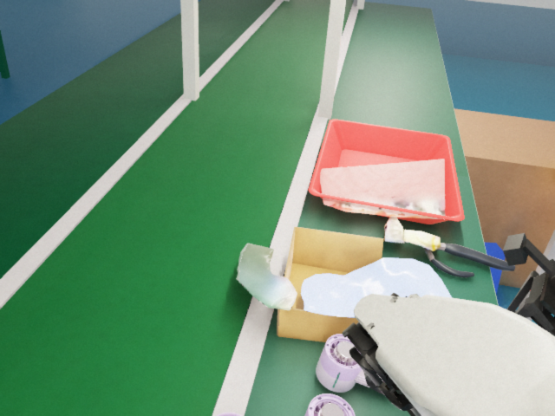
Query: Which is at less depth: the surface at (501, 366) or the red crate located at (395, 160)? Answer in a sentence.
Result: Checking the surface at (501, 366) against the red crate located at (395, 160), the one with less depth is the surface at (501, 366).
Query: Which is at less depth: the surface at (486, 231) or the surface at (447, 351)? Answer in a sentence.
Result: Checking the surface at (486, 231) against the surface at (447, 351), the one with less depth is the surface at (447, 351).
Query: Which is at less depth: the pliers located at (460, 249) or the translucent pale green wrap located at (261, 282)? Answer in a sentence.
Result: Checking the pliers located at (460, 249) against the translucent pale green wrap located at (261, 282), the one with less depth is the translucent pale green wrap.
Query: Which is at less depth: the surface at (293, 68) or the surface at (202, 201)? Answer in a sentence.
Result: Checking the surface at (293, 68) against the surface at (202, 201), the one with less depth is the surface at (202, 201).
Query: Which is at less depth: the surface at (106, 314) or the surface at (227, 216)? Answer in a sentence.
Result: Checking the surface at (106, 314) against the surface at (227, 216), the one with less depth is the surface at (106, 314).
